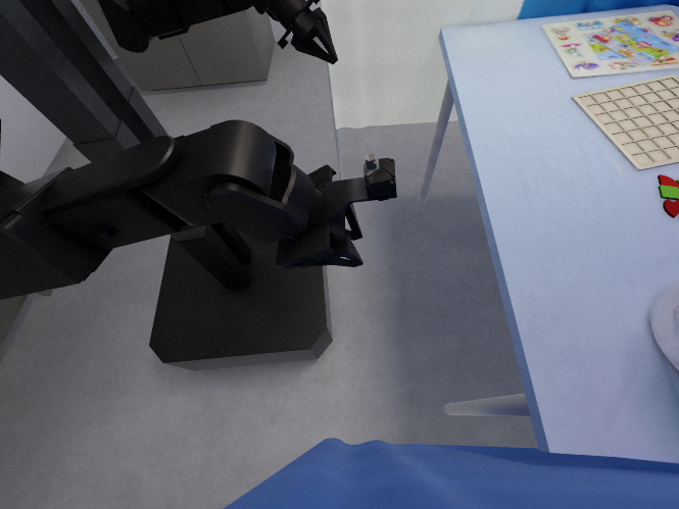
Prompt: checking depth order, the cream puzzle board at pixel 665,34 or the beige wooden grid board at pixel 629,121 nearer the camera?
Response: beige wooden grid board

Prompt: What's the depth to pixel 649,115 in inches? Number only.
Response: 25.8

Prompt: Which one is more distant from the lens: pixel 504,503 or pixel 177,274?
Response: pixel 177,274

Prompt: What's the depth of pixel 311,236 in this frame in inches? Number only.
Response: 11.4

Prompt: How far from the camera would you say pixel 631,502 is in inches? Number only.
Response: 10.3

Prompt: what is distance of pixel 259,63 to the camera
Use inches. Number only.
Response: 73.1

